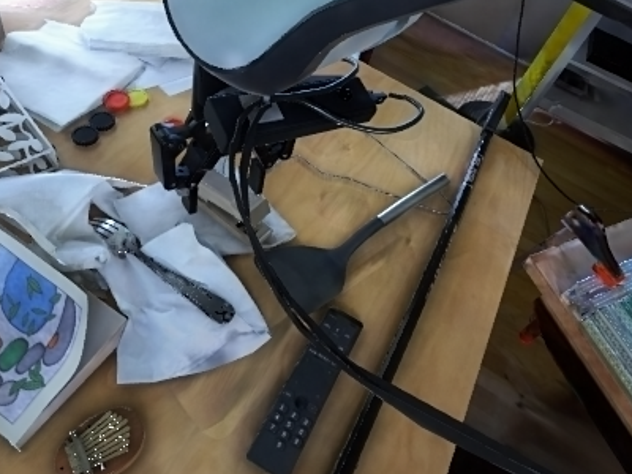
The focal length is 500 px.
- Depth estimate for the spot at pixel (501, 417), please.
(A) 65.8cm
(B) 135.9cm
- B
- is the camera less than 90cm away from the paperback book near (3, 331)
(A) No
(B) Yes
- B
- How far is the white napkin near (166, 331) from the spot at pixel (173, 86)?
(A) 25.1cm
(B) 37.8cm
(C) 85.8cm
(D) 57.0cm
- B
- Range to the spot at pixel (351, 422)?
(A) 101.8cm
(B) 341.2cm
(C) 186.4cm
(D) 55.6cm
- D
